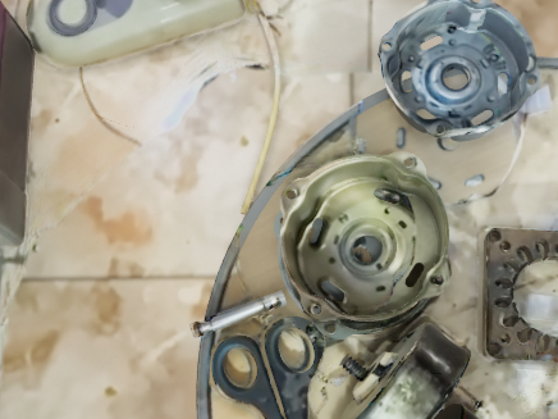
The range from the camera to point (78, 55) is 109.2cm.
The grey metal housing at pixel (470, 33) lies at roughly 59.5cm from the camera.
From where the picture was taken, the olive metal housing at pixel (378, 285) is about 52.9cm away.
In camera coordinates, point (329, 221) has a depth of 54.4cm.
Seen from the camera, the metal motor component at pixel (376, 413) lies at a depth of 46.1cm.
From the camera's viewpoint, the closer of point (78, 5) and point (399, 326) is point (399, 326).
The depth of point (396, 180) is 53.3cm.
